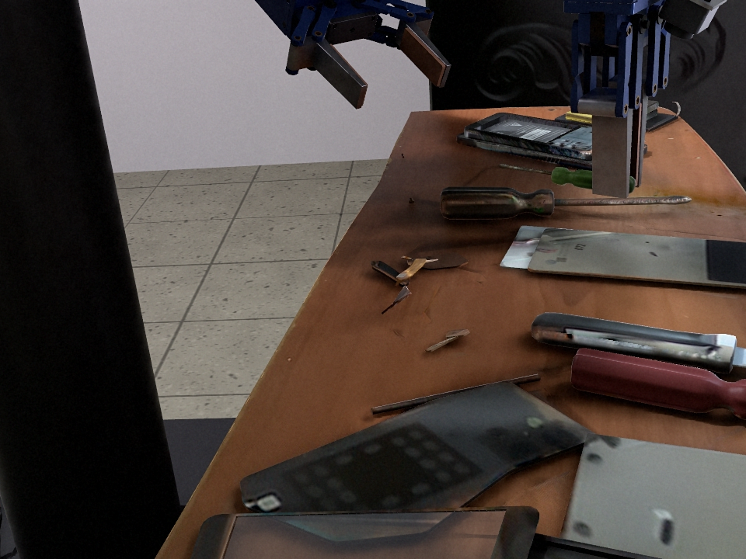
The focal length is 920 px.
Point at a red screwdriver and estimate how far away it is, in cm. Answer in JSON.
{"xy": [742, 395], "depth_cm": 40.0}
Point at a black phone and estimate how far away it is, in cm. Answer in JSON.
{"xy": [515, 133], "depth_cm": 78.2}
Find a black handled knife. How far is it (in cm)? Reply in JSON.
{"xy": [718, 345], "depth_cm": 44.1}
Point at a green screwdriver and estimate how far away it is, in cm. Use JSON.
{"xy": [558, 178], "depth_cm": 59.0}
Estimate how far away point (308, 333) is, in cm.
51.3
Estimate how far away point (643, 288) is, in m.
0.53
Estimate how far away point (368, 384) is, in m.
0.46
